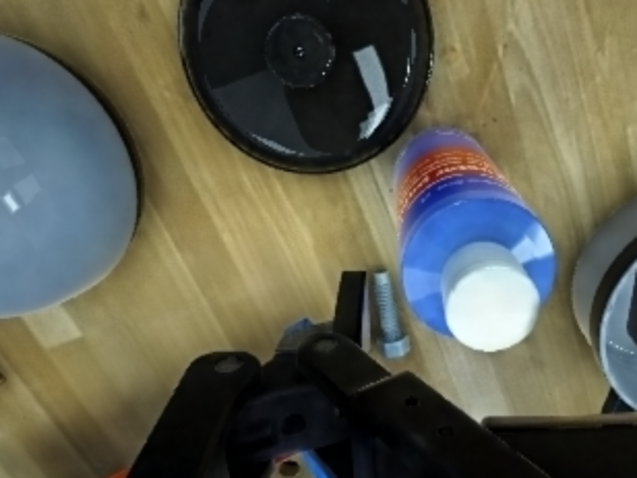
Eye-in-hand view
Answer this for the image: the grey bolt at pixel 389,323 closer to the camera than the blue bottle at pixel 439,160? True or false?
false
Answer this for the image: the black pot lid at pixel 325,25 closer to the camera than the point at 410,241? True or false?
false
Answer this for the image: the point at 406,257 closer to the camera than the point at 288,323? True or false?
true
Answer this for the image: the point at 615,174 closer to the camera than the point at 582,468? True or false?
false
